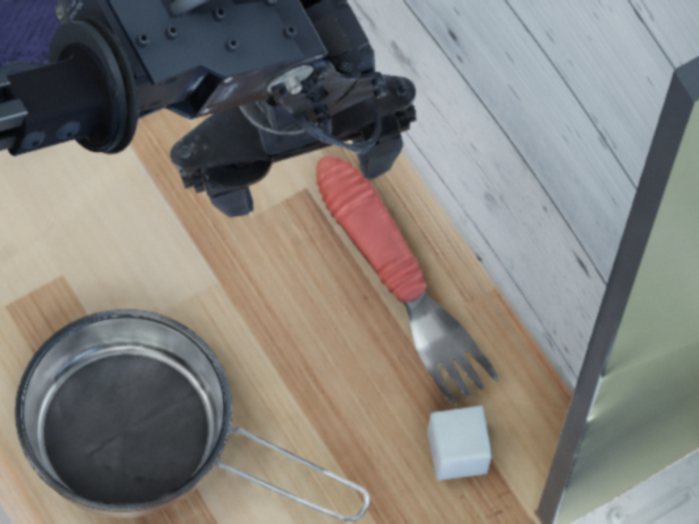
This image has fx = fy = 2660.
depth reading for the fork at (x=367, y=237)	48 in
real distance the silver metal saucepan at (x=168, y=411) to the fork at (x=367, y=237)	5 in
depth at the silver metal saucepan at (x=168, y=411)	47 in
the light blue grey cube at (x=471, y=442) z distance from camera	46 in
